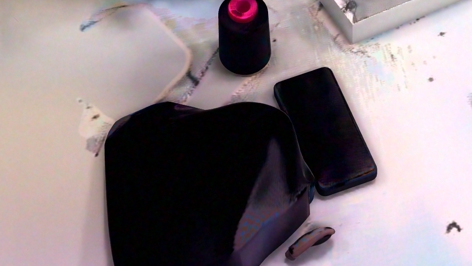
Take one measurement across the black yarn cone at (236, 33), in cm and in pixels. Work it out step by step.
Physical size ~ 6.2 cm
Edge pixels: (218, 34), (269, 33)
Size in pixels = sqrt((269 - 218)**2 + (34 - 33)**2) = 51 px
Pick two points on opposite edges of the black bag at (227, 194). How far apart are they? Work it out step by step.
Physical size ~ 24.9 cm
Edge pixels: (106, 194), (314, 194)
Size in pixels = 314 - 106 = 208 px
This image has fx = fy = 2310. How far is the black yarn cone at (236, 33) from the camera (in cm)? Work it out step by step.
Distance from the camera = focal length * physical size / size in pixels = 2310 * 6.2 / 51 = 280.8 cm
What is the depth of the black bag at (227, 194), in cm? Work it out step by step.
Distance from the camera = focal length * physical size / size in pixels = 2310 * 24.9 / 208 = 276.5 cm
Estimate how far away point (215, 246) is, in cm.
262.9
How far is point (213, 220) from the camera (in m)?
2.647
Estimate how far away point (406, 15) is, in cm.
287.1
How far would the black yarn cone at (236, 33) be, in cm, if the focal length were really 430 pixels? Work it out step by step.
Distance from the camera = focal length * physical size / size in pixels = 430 * 6.2 / 51 = 52.3 cm
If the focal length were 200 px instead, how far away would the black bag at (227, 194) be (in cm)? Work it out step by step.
Distance from the camera = focal length * physical size / size in pixels = 200 * 24.9 / 208 = 23.9 cm
